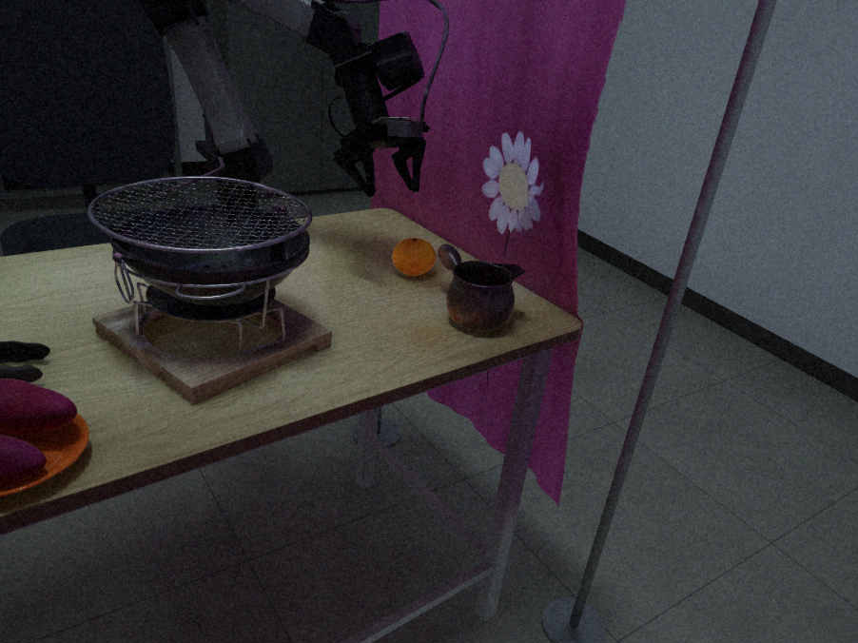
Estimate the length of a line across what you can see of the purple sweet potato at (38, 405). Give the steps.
Actual size ≈ 4.9 cm
Endpoints: (38, 386), (38, 433)
Size in pixels = 433 - 386 = 47 px
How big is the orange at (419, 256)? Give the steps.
Actual size ≈ 7.5 cm
Endpoints: (391, 256), (435, 256)
Size in pixels = 435 - 391 = 44 px
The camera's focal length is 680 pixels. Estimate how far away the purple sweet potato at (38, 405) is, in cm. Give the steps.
Distance from the camera = focal length · actual size / size in pixels = 680 · 4.9 / 47 = 70.9 cm
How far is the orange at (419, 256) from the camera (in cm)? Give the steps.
Distance from the camera = focal length · actual size / size in pixels = 680 · 7.5 / 44 = 115.9 cm
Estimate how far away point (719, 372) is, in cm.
260.8
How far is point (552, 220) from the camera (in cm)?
111.2
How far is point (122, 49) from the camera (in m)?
1.768
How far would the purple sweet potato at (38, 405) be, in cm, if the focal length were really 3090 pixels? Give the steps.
Distance from the camera = focal length · actual size / size in pixels = 3090 · 4.9 / 47 = 322.1 cm
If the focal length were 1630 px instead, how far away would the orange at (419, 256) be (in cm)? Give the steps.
Distance from the camera = focal length · actual size / size in pixels = 1630 · 7.5 / 44 = 277.8 cm
